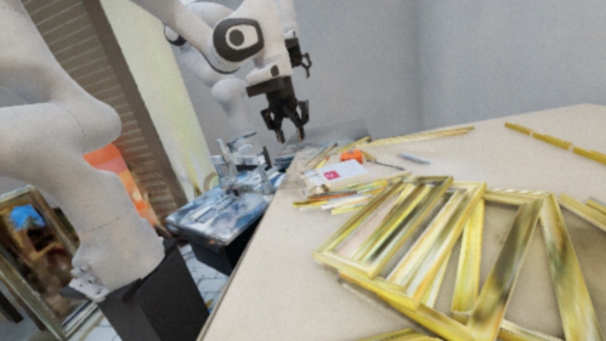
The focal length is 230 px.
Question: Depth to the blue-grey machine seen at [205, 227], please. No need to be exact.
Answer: 0.67 m

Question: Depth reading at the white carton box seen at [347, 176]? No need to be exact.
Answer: 0.66 m

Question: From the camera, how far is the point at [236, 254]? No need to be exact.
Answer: 0.71 m

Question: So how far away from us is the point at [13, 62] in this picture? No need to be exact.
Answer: 0.29 m

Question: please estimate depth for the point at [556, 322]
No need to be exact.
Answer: 0.30 m

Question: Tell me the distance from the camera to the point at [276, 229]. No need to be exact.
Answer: 0.54 m

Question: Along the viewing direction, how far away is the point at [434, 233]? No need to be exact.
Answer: 0.43 m

